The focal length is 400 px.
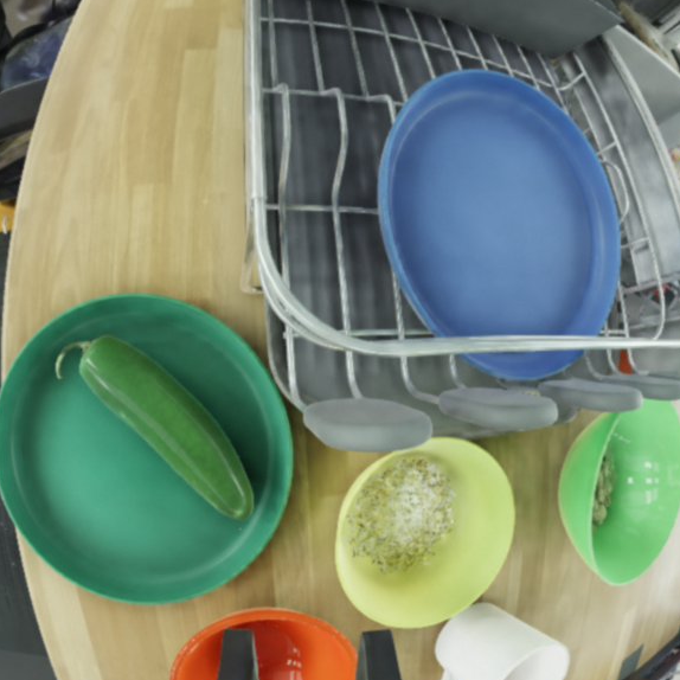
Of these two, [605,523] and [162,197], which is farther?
[605,523]

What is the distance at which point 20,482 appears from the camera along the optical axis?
18.2cm

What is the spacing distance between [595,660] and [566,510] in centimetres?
26.6

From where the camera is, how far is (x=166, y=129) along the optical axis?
24.9cm

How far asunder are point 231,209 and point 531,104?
21.3cm

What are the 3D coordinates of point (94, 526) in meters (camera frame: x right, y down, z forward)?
(-0.149, 0.113, 0.194)

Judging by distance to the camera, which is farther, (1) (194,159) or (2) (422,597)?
(1) (194,159)

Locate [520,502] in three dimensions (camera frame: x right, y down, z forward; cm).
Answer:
(14.7, 12.5, 28.0)

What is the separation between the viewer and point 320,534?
236 millimetres

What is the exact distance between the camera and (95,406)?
0.679 ft

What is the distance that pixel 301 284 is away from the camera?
0.229m

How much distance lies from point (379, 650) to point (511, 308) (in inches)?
8.03

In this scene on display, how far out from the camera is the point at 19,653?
2.110 feet

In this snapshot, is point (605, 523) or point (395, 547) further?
point (605, 523)

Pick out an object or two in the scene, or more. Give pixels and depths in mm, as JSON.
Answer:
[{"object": "yellow bowl", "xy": [386, 595], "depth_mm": 220}, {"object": "grey dish rack", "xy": [647, 172], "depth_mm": 253}, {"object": "bright green bowl", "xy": [662, 453], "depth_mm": 283}, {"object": "white mug", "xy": [521, 666], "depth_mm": 217}, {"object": "blue dish", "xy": [469, 183], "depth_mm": 213}]

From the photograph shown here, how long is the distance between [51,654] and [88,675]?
0.102 feet

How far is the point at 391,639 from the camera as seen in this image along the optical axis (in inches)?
2.82

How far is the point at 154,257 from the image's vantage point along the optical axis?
0.767 ft
